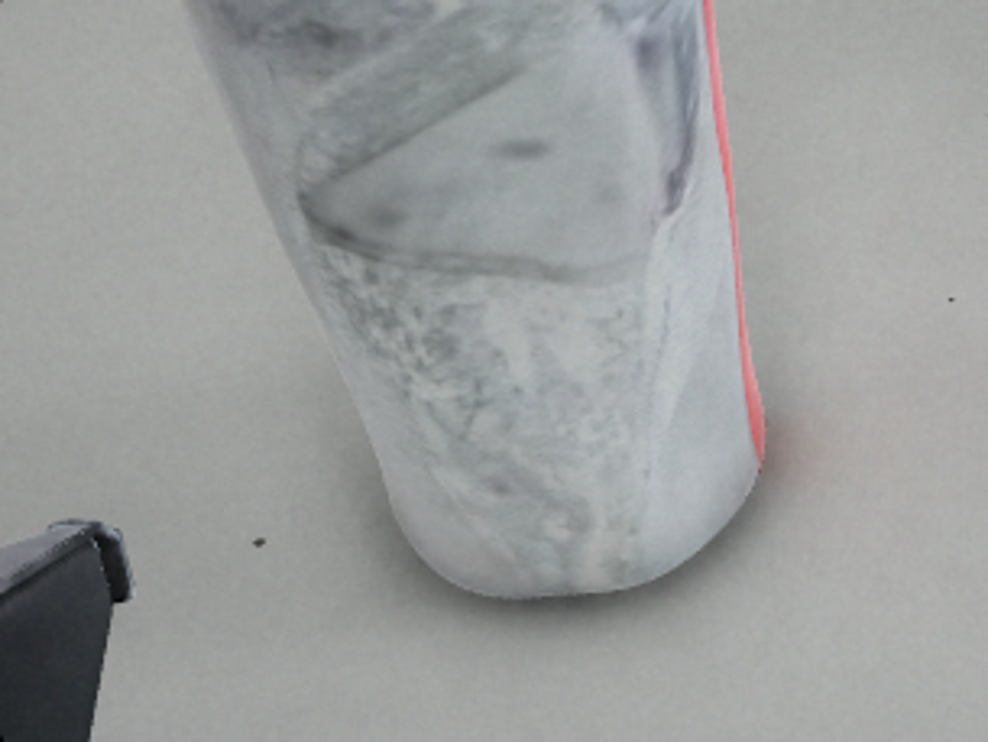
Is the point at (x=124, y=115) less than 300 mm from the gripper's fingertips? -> Yes.
